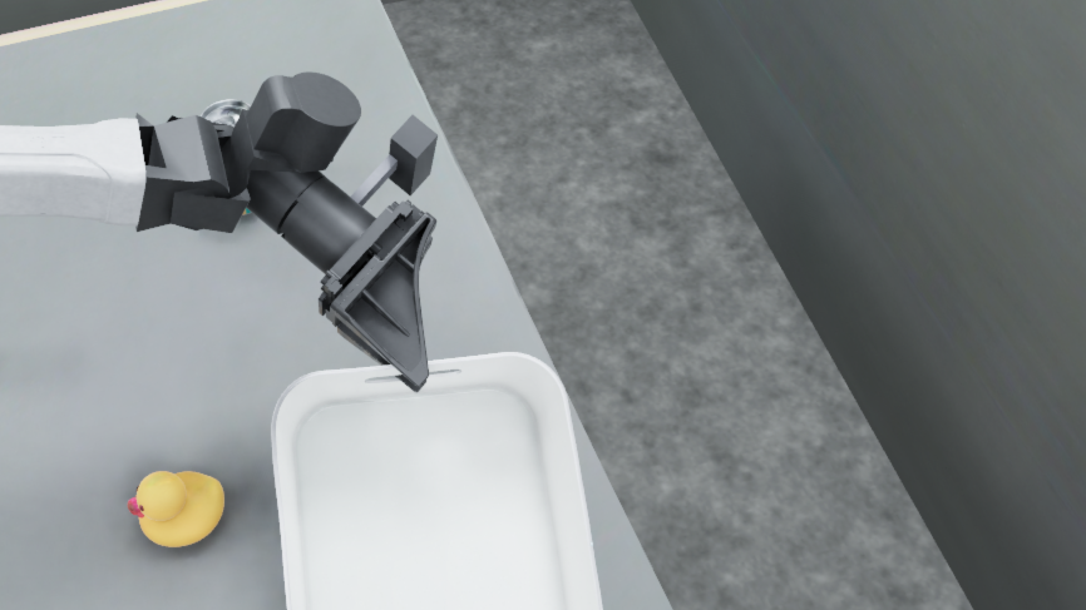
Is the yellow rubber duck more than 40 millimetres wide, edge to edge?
yes

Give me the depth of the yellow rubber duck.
It's about 1073 millimetres away.

